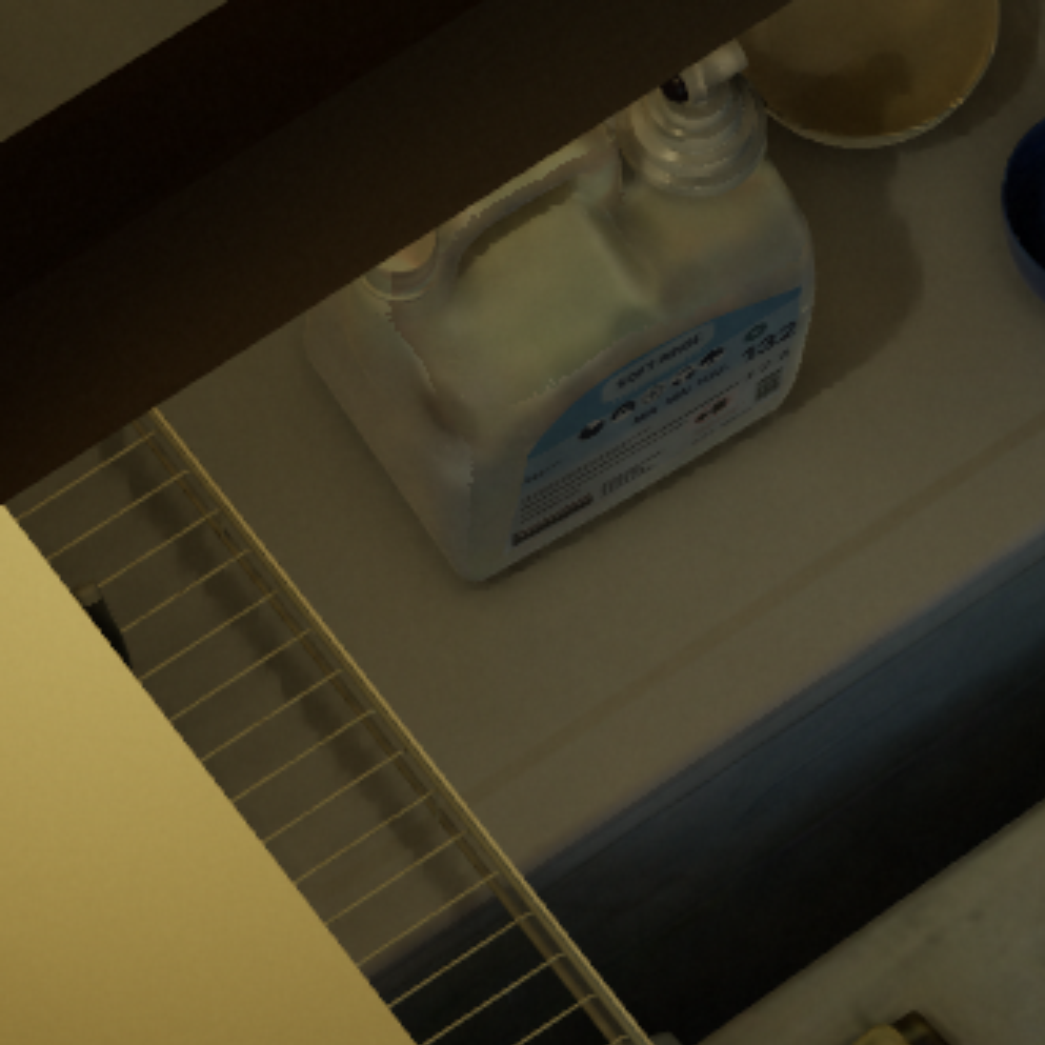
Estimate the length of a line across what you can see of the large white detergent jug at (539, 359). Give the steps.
True span ≈ 24.3 cm
Edge pixels: (382, 460), (793, 199)
Span in pixels = sqrt((793 - 382)^2 + (460 - 199)^2) = 487 px
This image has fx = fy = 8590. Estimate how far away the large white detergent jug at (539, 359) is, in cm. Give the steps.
Distance = focal length * true span / span in pixels = 8590 * 24.3 / 487 = 428.6 cm
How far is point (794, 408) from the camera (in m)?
4.312
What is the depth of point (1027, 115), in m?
4.382
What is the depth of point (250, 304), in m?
2.730
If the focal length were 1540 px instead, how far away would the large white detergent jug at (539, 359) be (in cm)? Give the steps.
Distance = focal length * true span / span in pixels = 1540 * 24.3 / 487 = 76.8 cm
